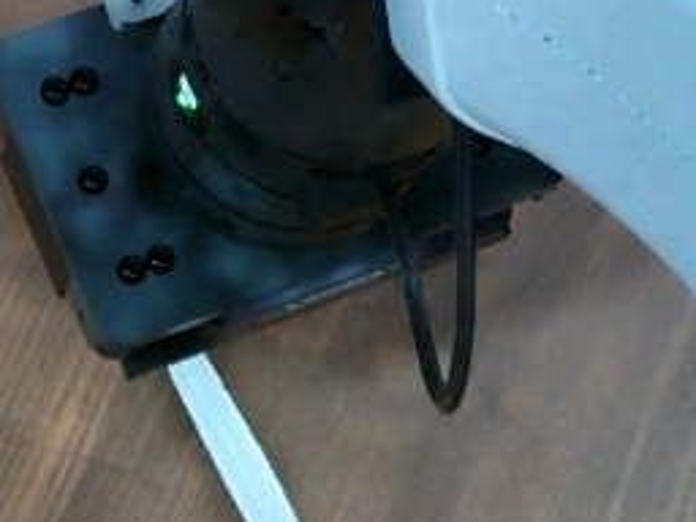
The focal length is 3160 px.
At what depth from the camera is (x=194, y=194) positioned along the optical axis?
0.60 metres

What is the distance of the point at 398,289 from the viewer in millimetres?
764

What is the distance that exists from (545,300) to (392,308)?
0.04 m

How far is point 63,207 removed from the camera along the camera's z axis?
0.60 meters

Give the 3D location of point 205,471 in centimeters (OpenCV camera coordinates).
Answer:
(-3.3, 4.9, 72.9)

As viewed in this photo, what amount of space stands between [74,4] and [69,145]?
21.5 centimetres

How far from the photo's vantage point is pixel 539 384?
2.459ft

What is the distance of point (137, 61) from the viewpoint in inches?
24.09

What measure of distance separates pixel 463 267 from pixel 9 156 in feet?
0.40

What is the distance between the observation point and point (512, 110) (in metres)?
0.42

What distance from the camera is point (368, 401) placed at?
29.28 inches

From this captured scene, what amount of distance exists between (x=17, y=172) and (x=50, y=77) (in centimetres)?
2.0

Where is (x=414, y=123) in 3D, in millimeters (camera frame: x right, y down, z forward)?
(11, -23, 535)

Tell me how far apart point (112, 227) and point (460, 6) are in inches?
7.74

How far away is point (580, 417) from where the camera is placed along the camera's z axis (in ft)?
2.44

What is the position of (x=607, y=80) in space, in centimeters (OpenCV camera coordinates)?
(3.2, -2.2, 38.7)

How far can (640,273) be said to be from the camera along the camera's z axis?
0.77 metres
